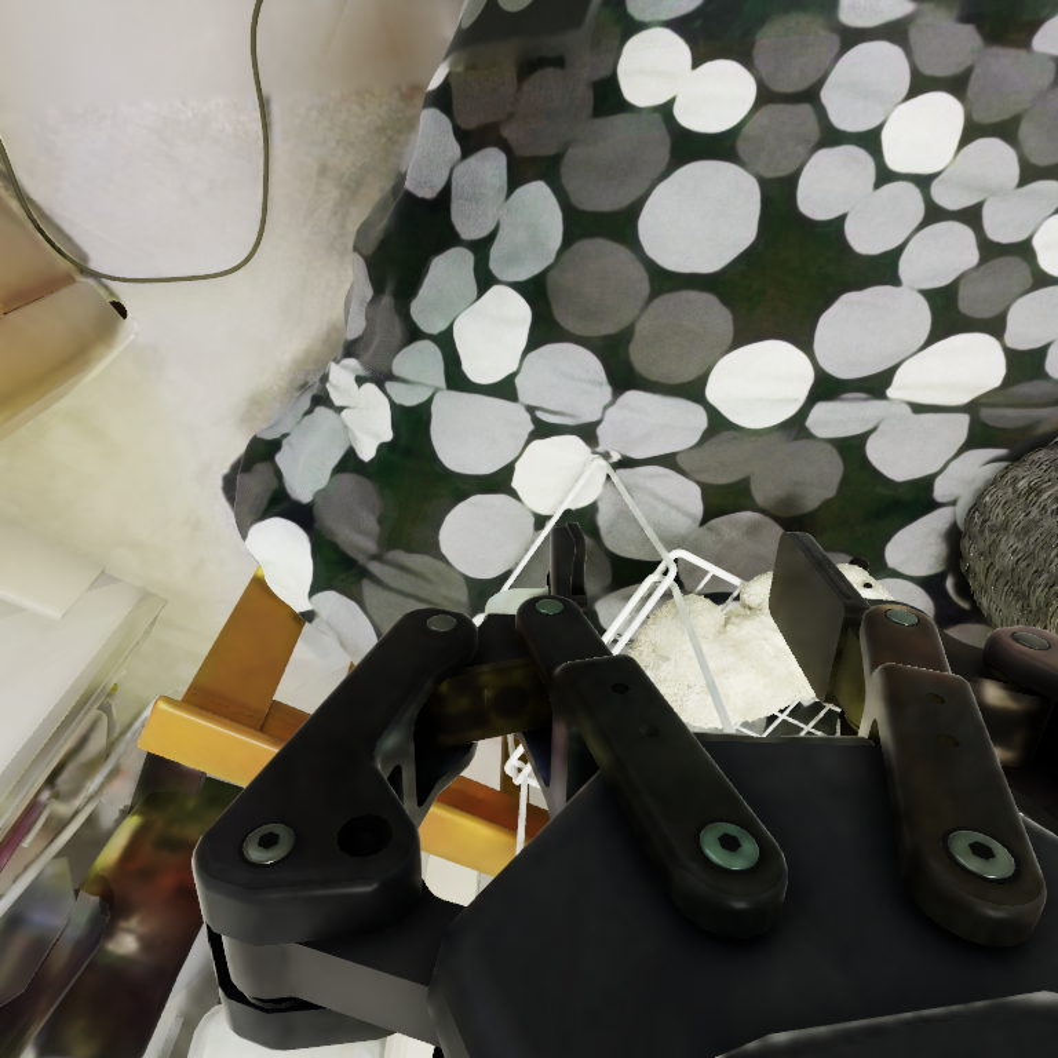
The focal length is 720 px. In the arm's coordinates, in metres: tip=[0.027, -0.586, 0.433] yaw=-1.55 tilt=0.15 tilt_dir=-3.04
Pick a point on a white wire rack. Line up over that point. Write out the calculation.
White wire rack: pixel (659, 544)
Going straight down, the gripper lands at: (580, 230)
Offset right in the image ≈ 0.061 m
Offset up in the image ≈ -0.189 m
Image right, in the arm's axes = (cos(yaw), sin(yaw)) = (cos(-1.55), sin(-1.55)) = (0.021, -1.000)
Image up, in the arm's axes = (-sin(yaw), cos(yaw)) = (1.000, 0.021)
Move = offset right * image right + offset up * image up = 0.061 * (0.021, -1.000) + (-0.189) * (1.000, 0.021) = (-0.188, -0.065) m
New position = tip + move = (0.027, -0.586) + (-0.188, -0.065) = (-0.161, -0.651) m
Length of the move = sqrt((-0.188)^2 + (-0.065)^2) = 0.199 m
Already lined up (within 0.02 m)? 0.199 >= 0.02, so no
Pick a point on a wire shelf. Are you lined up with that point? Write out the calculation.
Wire shelf: pixel (678, 597)
Going straight down, the gripper lands at: (580, 230)
Offset right in the image ≈ 0.069 m
Offset up in the image ≈ -0.199 m
Image right, in the arm's axes = (cos(yaw), sin(yaw)) = (cos(-1.55), sin(-1.55)) = (0.021, -1.000)
Image up, in the arm's axes = (-sin(yaw), cos(yaw)) = (1.000, 0.021)
Move = offset right * image right + offset up * image up = 0.069 * (0.021, -1.000) + (-0.199) * (1.000, 0.021) = (-0.198, -0.073) m
New position = tip + move = (0.027, -0.586) + (-0.198, -0.073) = (-0.171, -0.659) m
Length of the move = sqrt((-0.198)^2 + (-0.073)^2) = 0.211 m
Lined up (within 0.02 m)? 0.211 >= 0.02, so no
